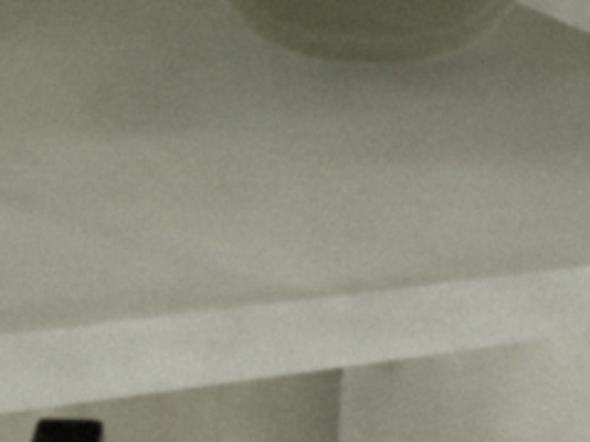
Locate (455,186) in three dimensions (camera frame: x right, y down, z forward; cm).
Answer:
(2.9, -0.6, 25.2)

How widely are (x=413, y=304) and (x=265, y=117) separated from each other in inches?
3.43

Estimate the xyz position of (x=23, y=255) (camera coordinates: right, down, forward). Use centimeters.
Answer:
(-4.1, 0.5, 21.4)

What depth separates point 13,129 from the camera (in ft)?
0.896

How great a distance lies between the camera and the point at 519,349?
0.421 metres

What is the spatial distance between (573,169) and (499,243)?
0.043 m

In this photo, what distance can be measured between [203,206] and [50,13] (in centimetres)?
14.7

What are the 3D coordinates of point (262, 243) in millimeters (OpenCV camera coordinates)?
(-5, 4, 223)

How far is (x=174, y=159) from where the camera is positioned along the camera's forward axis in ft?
0.853

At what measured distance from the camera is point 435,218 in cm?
23.7

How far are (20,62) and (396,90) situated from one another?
8.5 centimetres

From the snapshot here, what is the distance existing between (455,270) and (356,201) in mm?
32

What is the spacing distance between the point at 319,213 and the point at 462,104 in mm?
76

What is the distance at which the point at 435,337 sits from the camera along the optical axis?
0.703 ft

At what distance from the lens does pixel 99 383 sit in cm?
19.6

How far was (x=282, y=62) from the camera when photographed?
1.078 ft

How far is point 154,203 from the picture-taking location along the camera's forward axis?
0.238m

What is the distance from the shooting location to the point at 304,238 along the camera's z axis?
0.226 meters
